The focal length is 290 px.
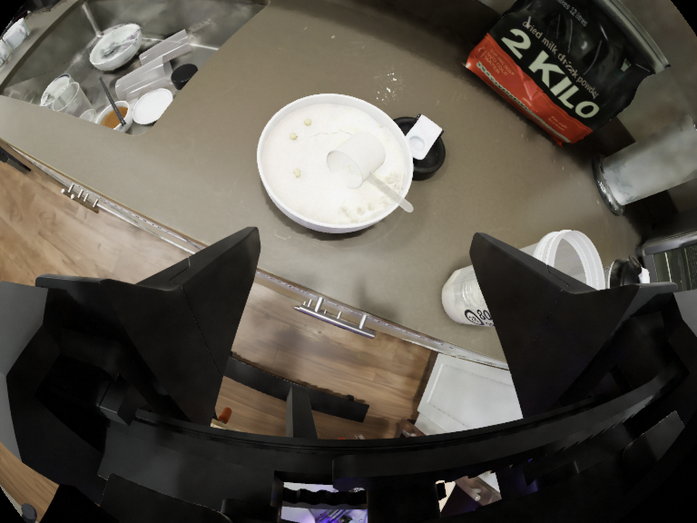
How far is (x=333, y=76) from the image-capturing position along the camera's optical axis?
375 millimetres

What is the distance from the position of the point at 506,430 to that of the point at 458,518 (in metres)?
0.037

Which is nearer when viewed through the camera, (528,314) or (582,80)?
(528,314)

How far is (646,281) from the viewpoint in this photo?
247 millimetres

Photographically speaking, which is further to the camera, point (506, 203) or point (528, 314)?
point (506, 203)

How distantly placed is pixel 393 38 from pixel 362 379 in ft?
4.095

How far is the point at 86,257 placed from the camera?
102.7 cm

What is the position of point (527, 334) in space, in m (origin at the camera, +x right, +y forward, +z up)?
(0.056, 0.075, -0.023)

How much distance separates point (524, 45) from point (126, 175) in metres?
0.636

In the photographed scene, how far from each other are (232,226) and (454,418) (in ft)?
3.162

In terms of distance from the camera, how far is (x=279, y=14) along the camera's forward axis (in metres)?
0.382

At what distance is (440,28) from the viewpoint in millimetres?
459

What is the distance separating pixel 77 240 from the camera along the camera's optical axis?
1.023 m

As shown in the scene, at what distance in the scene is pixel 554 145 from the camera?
46.3cm

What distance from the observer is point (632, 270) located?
0.264 m

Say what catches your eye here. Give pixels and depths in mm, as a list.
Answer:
- paper towel roll (634, 171): 378 mm
- powder (333, 113): 301 mm
- white plastic scoop (370, 158): 268 mm
- white bowl (377, 116): 306 mm

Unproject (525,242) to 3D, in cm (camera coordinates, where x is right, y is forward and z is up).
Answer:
(28.1, 39.6, 3.0)

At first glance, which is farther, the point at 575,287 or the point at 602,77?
the point at 602,77
